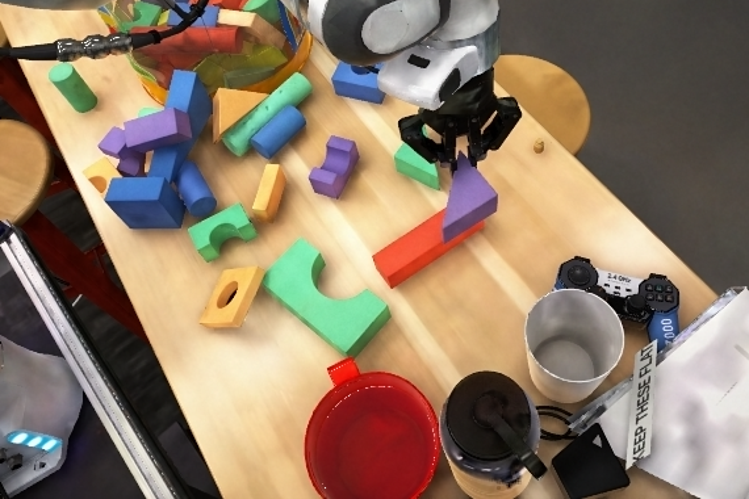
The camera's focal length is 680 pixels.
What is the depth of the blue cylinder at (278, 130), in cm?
98.5
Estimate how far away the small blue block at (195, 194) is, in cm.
94.4
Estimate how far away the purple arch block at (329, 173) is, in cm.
94.8
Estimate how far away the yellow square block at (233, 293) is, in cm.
80.2
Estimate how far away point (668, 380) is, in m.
0.71
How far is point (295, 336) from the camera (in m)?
0.83
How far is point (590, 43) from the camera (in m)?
2.39
